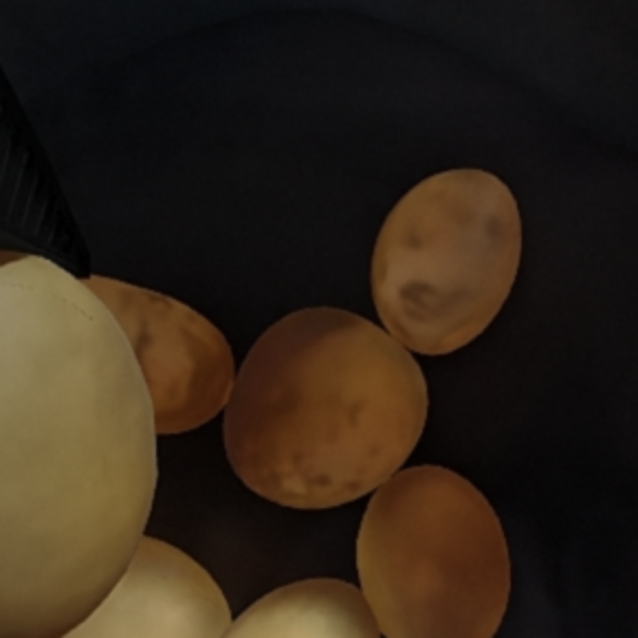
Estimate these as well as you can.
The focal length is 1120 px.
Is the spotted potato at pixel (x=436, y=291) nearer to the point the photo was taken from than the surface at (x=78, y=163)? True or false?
true
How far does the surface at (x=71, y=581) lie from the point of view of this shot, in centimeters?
18.9 centimeters
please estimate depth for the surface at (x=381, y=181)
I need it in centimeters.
33.2 centimeters
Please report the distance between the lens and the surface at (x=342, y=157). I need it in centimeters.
33.3 centimeters
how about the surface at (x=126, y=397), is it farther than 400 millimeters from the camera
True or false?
false
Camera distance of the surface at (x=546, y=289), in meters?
0.307 meters
